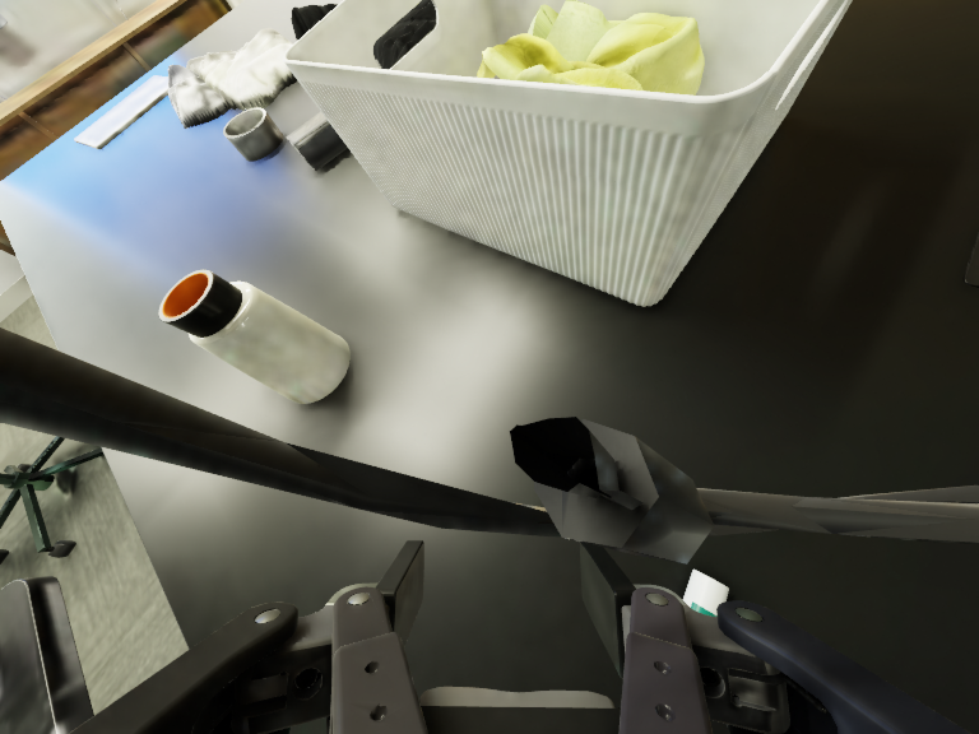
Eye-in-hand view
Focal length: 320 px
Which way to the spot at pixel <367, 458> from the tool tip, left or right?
Left
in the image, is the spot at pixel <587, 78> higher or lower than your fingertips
Higher
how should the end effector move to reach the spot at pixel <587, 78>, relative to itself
Right 73 mm, up 320 mm, forward 90 mm
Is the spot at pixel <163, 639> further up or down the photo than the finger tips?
Down
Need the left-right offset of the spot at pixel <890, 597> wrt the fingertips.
Right 204 mm
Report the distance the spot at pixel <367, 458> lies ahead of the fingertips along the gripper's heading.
152 mm
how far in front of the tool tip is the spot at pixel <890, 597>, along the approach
45 mm
